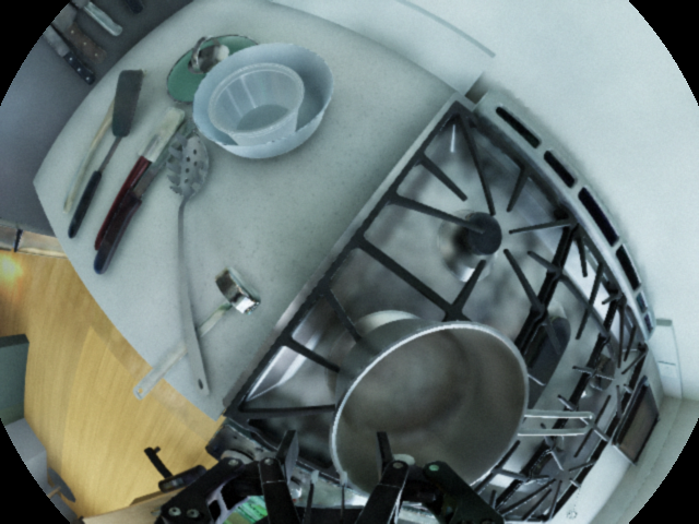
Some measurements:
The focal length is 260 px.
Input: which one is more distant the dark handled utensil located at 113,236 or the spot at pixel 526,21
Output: dark handled utensil located at 113,236
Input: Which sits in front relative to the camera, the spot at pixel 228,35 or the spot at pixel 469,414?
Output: spot at pixel 469,414
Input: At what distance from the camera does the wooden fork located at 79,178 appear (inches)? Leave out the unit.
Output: 10.7
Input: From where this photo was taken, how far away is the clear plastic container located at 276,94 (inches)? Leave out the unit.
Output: 11.8
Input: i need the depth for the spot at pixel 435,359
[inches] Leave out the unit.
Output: 10.5
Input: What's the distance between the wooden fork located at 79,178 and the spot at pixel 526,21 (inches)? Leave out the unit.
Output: 28.6
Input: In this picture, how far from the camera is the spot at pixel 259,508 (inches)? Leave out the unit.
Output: 16.6
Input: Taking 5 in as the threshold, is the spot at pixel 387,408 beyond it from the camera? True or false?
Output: true
